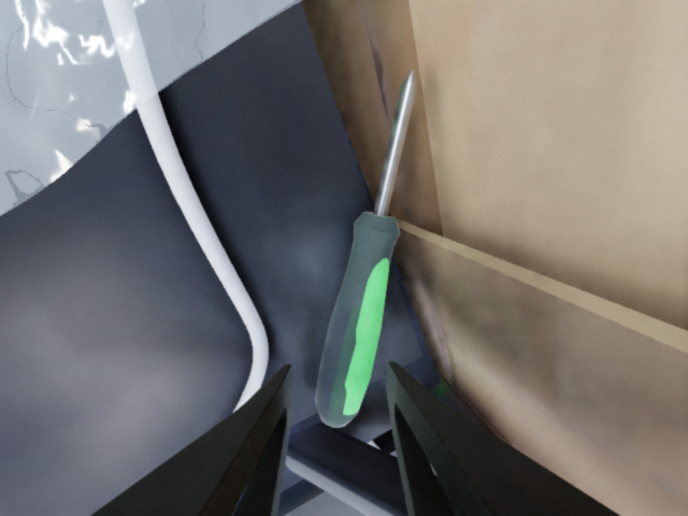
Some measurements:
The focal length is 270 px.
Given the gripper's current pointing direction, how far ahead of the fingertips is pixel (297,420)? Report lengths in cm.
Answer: Around 1.4 cm
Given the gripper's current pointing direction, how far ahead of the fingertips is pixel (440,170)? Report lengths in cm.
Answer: Around 2.3 cm
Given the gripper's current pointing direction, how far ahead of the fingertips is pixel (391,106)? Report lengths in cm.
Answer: Around 4.6 cm
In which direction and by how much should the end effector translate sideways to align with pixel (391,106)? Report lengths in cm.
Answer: Right by 2.4 cm
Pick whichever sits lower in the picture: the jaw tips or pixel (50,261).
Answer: The jaw tips
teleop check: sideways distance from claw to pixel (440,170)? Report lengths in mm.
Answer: Right by 40 mm
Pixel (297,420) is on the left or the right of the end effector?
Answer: Left
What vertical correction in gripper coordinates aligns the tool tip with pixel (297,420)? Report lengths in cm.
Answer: Down by 3.9 cm
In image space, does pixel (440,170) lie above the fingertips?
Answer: Yes
